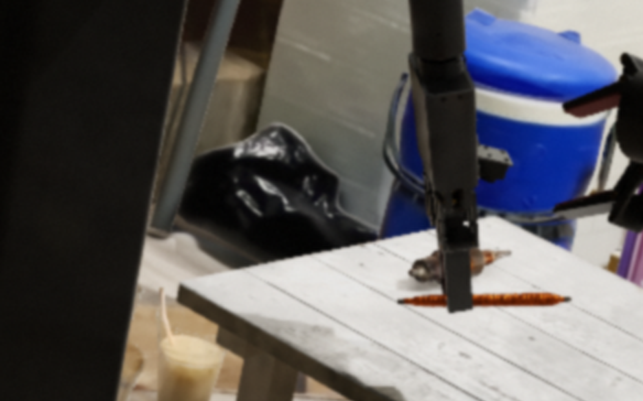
Order the spot at pixel [321, 238] and the spot at pixel [447, 189] by distance to the camera: which is closest?

The spot at pixel [447, 189] is in front.

What's the camera's distance to the spot at pixel [460, 259], in cm?

It's roughly 232 centimeters from the lens.

In this image, which is closer: the spot at pixel [270, 376] or the spot at pixel [568, 176]?

The spot at pixel [270, 376] is the nearer one.

How far into the scene is the spot at pixel [8, 152], counting from the camera, in cm?

Somewhere near 176 centimeters.

Not the pixel distance, the real one: how far is the spot at pixel [568, 176] from the spot at pixel [270, 376], in cm?

Roughly 69 centimeters.

How far is the spot at pixel [321, 238] from the spot at pixel [447, 189], in cm?

It's about 98 centimeters.

What distance separates the spot at pixel [70, 244] from the camera, in cm?

183 centimeters, roughly.

